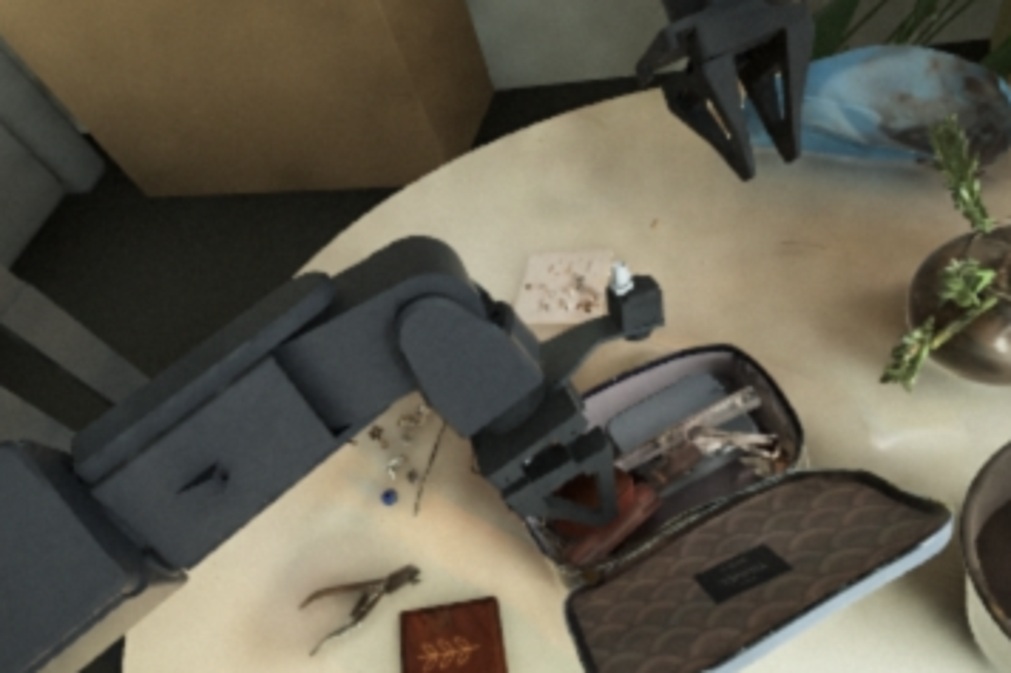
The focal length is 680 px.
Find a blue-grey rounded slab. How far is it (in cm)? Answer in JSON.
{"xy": [691, 398], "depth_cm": 50.1}
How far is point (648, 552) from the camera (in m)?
0.42
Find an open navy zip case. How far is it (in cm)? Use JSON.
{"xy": [765, 589], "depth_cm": 34.1}
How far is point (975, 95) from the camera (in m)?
0.54
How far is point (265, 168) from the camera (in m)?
2.04
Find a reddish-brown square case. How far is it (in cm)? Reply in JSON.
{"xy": [438, 646], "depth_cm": 47.7}
